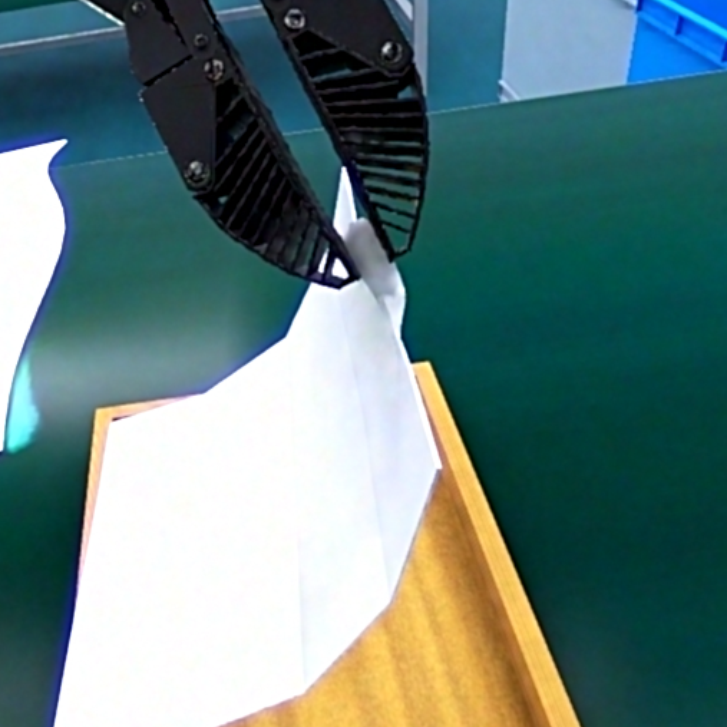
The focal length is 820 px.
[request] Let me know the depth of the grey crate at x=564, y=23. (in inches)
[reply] 62.0 inches.
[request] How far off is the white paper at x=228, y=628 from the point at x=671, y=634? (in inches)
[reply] 6.3 inches.
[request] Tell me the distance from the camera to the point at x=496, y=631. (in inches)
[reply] 11.8 inches.
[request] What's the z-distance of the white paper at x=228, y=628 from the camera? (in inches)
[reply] 10.1 inches.
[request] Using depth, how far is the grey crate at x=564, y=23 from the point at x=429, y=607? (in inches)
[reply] 58.4 inches.
